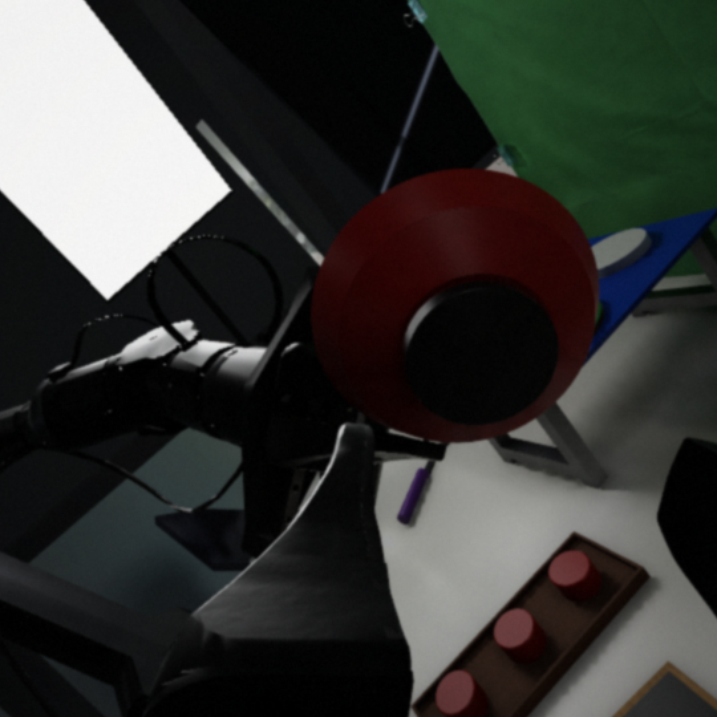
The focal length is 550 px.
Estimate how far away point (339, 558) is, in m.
0.070
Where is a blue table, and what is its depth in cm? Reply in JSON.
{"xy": [624, 264], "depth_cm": 61.0}
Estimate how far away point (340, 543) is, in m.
0.074
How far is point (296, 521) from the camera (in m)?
0.079
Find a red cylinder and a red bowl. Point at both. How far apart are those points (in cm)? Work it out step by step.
Red cylinder: pixel (523, 636), depth ≈ 43.3 cm
Red bowl: pixel (505, 307), depth ≈ 16.1 cm
Difference in the image plane ≈ 27.2 cm
Depth difference = 43.3 − 16.1 = 27.2 cm
Straight-line distance = √(difference in the image plane² + depth difference²) = √(27.2² + 27.2²) = 38.5 cm
